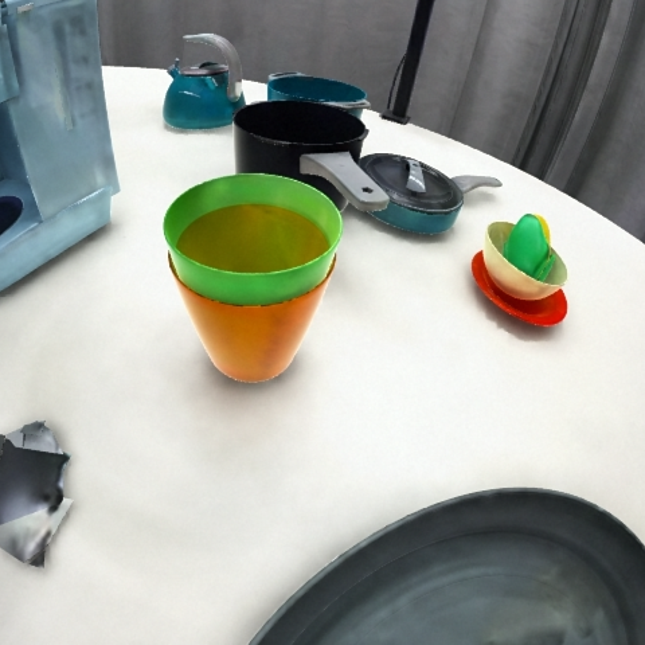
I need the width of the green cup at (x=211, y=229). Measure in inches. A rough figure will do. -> around 3 inches
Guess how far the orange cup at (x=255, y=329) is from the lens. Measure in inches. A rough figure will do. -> around 6 inches
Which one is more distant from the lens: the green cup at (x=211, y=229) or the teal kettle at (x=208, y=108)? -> the teal kettle
